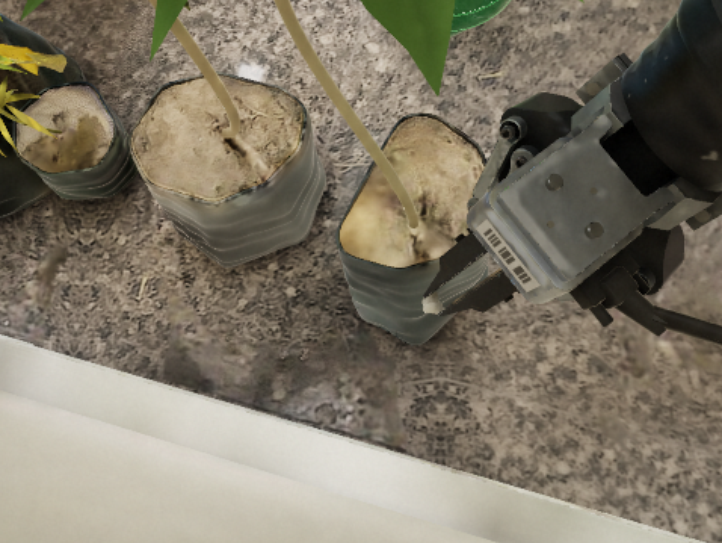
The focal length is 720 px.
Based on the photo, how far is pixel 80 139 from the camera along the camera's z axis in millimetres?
498

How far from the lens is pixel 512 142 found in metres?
0.295

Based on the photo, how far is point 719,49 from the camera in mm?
220

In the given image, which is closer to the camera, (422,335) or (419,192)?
(419,192)

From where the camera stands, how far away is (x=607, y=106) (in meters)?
0.251

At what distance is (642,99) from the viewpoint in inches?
9.73

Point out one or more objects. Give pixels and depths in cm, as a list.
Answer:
- small plant bag (59, 147): 49.8 cm

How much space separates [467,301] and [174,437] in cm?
24.2

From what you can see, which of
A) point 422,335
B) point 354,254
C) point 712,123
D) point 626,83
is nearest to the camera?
point 712,123

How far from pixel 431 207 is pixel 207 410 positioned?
205mm

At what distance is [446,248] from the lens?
1.403ft

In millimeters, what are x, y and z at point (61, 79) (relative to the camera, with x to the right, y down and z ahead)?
(-232, -149, 546)

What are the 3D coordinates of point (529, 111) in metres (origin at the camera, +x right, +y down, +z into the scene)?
(0.067, -0.064, 0.290)

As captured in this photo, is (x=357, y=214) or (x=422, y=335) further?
(x=422, y=335)

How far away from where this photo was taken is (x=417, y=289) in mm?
452

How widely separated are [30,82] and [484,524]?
1.452 feet

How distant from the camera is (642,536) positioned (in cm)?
46.2

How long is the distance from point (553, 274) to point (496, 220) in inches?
0.99
